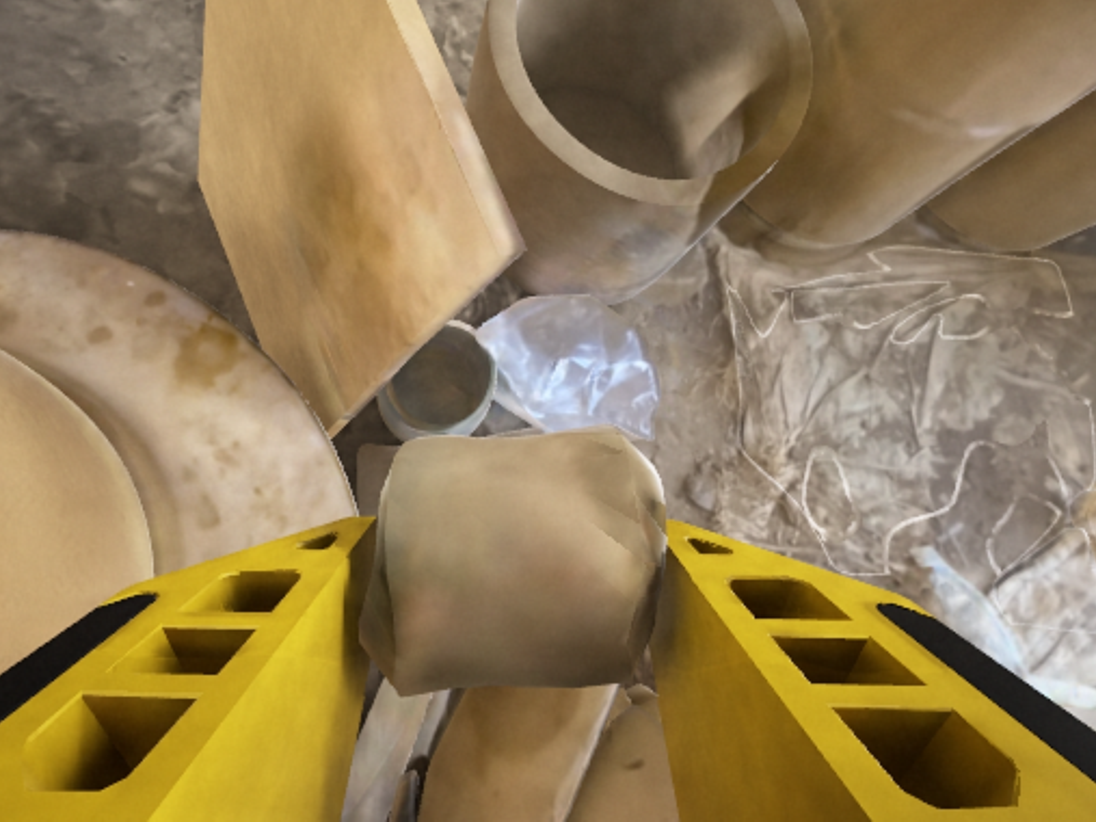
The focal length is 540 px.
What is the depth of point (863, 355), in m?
0.643
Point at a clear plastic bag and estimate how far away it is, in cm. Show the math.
Location: (567, 338)
Opposite edges: (469, 353), (656, 372)
Span in the image = sqrt((656 - 469)^2 + (372 - 353)^2) = 188 px
Physical span: about 16.3 cm
Depth = focal length * physical span / span in the image = 540 * 16.3 / 188 = 46.8 cm
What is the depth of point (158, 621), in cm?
6.1
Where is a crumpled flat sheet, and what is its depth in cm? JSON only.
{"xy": [837, 375], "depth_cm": 62.6}
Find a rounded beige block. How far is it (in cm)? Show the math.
Location: (569, 606)
Opposite edges: (371, 568), (665, 551)
Span in the image = sqrt((665 - 371)^2 + (568 - 551)^2) = 294 px
Physical span: about 4.3 cm
Depth = focal length * physical span / span in the image = 540 * 4.3 / 294 = 7.9 cm
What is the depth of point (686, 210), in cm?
40.0
